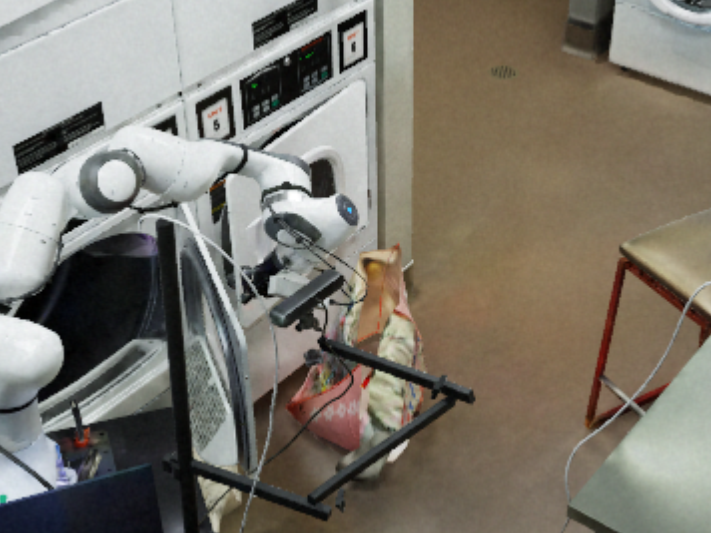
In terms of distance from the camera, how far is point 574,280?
13.551 ft

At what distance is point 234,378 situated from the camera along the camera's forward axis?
2.67 m

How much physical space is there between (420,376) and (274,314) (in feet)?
0.89

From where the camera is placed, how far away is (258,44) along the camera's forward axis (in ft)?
9.94

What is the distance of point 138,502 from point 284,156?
805 millimetres

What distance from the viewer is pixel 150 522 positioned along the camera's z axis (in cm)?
192.1

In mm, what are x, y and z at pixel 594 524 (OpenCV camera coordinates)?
(396, 428, 2110)

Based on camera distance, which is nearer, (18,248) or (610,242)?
(18,248)

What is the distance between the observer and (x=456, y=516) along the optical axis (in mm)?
3333

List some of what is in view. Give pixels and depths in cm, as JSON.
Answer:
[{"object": "stool", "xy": [704, 250], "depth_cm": 317.8}]

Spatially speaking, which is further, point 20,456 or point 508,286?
point 508,286

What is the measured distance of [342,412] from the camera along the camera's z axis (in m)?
3.49

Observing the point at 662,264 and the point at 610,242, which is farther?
the point at 610,242

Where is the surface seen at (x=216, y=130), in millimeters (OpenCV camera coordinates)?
(-325, -318, 3023)

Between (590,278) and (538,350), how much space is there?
0.41 m

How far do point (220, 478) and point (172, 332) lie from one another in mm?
290

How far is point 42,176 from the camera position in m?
2.13

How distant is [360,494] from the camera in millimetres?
3402
